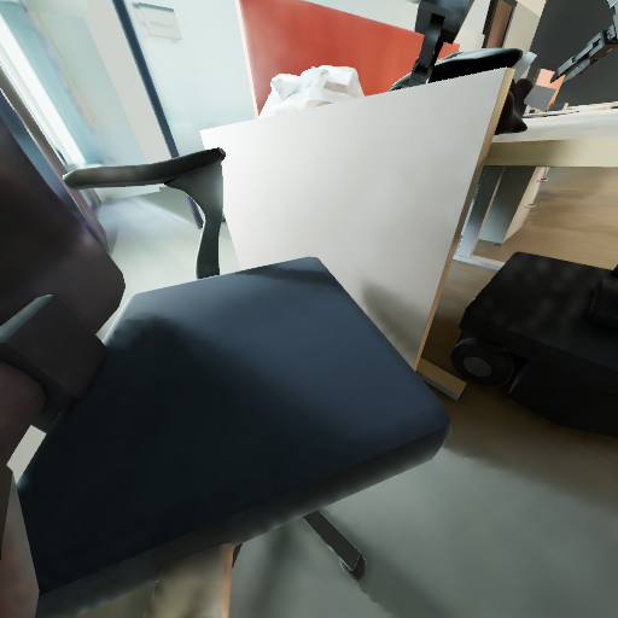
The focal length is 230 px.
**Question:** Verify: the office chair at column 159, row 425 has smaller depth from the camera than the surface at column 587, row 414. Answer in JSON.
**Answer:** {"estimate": true}

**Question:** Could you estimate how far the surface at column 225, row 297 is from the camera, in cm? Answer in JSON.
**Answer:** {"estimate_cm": 39.6}

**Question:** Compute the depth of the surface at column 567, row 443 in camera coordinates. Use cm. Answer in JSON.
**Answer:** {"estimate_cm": 65.3}

